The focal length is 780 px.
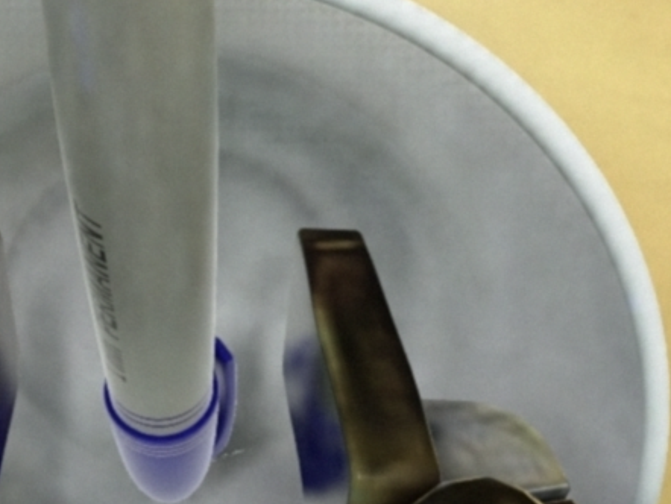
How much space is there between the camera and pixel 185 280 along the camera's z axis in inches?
3.14

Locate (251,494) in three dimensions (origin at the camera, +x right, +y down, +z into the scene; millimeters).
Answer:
(-16, 51, 157)

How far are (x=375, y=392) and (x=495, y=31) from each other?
115 mm

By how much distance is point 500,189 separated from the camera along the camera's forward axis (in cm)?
10.0

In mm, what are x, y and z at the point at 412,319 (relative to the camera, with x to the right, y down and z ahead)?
(15, 13, 148)

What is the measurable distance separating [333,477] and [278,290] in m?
0.09

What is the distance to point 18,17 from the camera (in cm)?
8.0

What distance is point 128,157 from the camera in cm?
6.2

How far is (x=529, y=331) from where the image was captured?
11.4 centimetres

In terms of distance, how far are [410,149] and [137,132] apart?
0.07 meters

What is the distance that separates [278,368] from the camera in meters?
0.16

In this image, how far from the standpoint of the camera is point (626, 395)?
0.09 metres

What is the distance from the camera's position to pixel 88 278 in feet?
0.27
